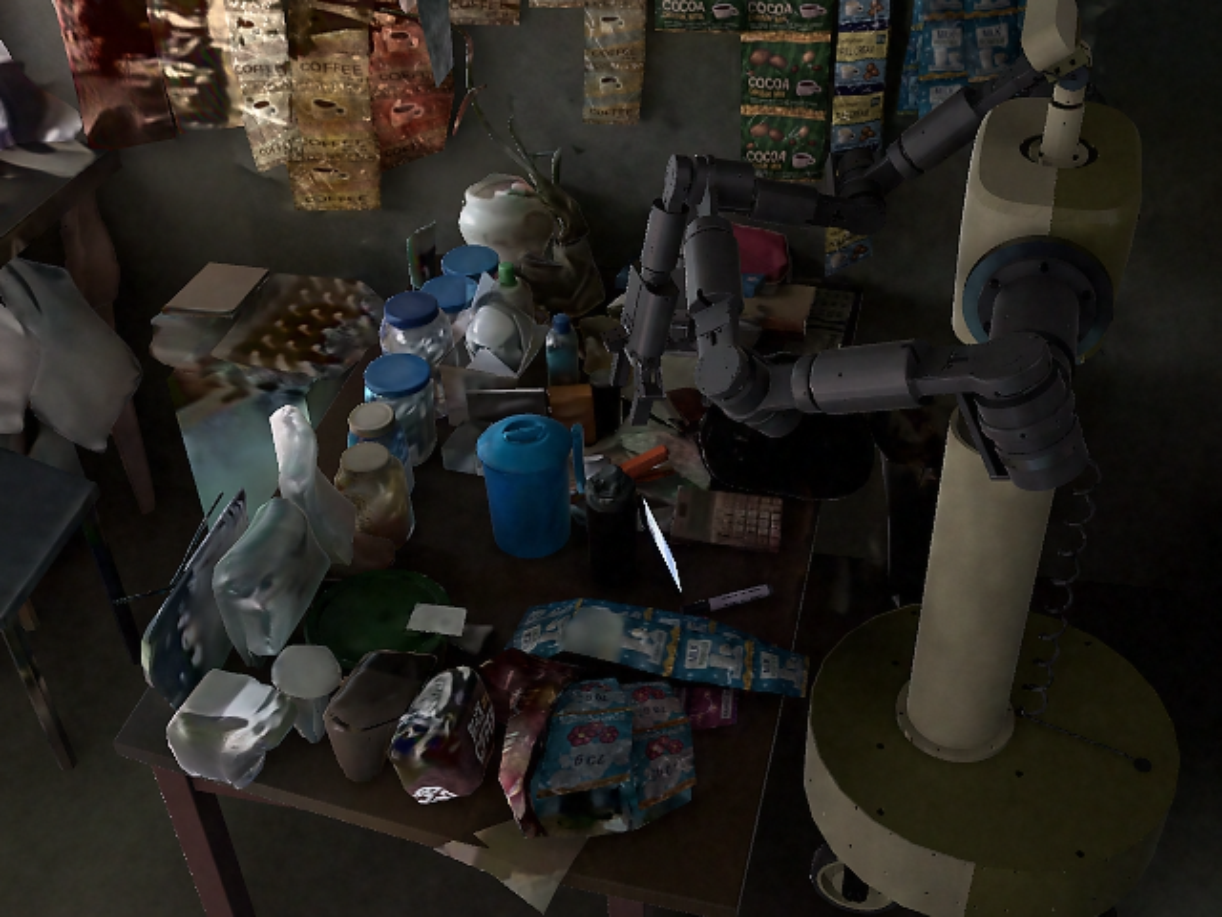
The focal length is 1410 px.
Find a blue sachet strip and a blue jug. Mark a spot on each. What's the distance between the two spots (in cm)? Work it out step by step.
Blue sachet strip: pixel (692, 660), depth: about 188.8 cm
Blue jug: pixel (526, 512), depth: about 206.3 cm
Gap in the image plane: about 30.0 cm
Depth gap = 206.3 - 188.8 = 17.5 cm
Total distance = sqrt(gap in the image plane^2 + depth gap^2) = sqrt(30.0^2 + 17.5^2) = 34.7 cm
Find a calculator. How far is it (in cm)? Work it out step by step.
Position in the image: (715, 524)
Edges: (674, 514), (780, 526)
Size in pixels = sqrt((780 - 674)^2 + (526 - 514)^2) = 107 px
Actual size: about 16.4 cm
Distance = focal length * actual size / size in pixels = 1410 * 16.4 / 107 = 216.1 cm
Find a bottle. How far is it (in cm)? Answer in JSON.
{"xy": [568, 360], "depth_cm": 230.0}
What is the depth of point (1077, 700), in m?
2.353
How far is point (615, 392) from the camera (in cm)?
232.7
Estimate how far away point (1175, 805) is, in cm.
261.5
